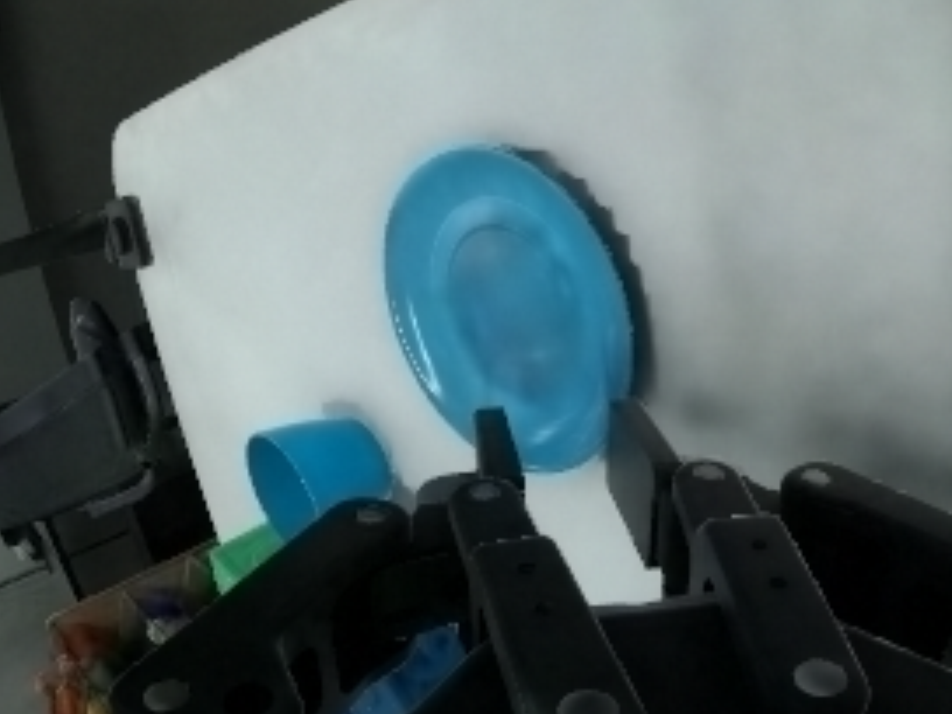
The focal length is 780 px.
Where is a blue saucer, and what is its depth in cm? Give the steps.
Pixel: (505, 246)
Endpoints: (431, 154), (585, 461)
Size in pixels = √((585 - 431)² + (461 - 154)²) = 343 px
True size ≈ 9.7 cm
Distance = focal length · true size / size in pixels = 780 · 9.7 / 343 = 22.1 cm
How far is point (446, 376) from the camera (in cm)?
25.4
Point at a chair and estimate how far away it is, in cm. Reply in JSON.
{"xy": [26, 442], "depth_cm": 160.9}
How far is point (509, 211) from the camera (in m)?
0.209
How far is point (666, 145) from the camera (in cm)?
16.7
